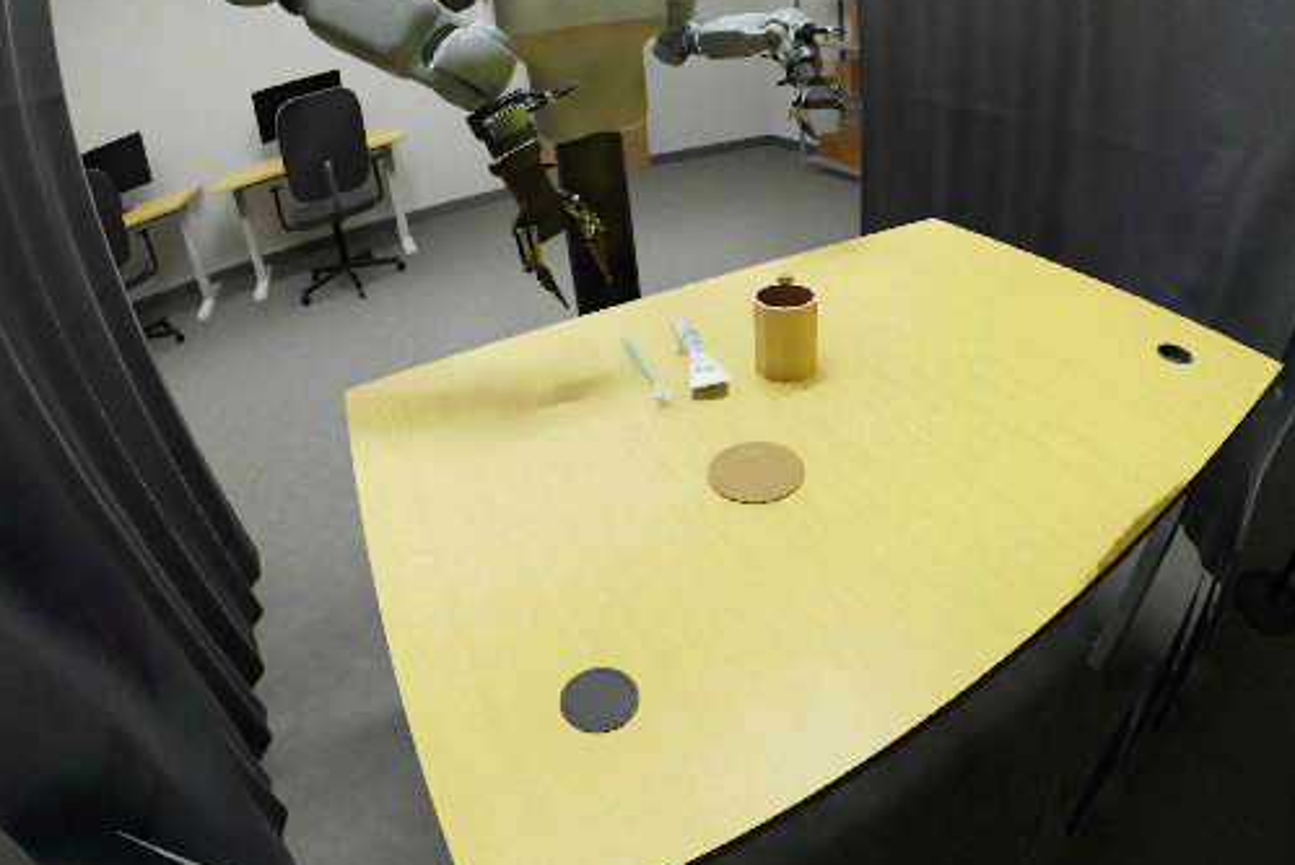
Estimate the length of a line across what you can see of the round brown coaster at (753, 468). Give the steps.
Real size ~ 9.9 cm
Opposite edges: (708, 472), (804, 472)
Size in pixels = 804 - 708 = 96 px
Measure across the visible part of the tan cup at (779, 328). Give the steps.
Real size ~ 7.9 cm
Opposite edges: (753, 328), (816, 328)
Size in pixels = 816 - 753 = 63 px
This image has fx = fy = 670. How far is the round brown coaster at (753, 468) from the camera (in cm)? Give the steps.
Distance = focal length * real size / size in pixels = 670 * 9.9 / 96 = 69.1 cm
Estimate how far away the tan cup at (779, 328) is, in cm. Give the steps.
Distance = focal length * real size / size in pixels = 670 * 7.9 / 63 = 84.0 cm
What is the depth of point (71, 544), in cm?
64.5
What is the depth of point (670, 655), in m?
0.497
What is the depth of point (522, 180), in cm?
73.3
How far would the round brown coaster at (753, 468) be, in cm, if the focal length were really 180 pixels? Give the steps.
Distance = focal length * real size / size in pixels = 180 * 9.9 / 96 = 18.6 cm
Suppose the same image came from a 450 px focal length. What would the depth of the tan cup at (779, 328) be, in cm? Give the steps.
Distance = focal length * real size / size in pixels = 450 * 7.9 / 63 = 56.4 cm
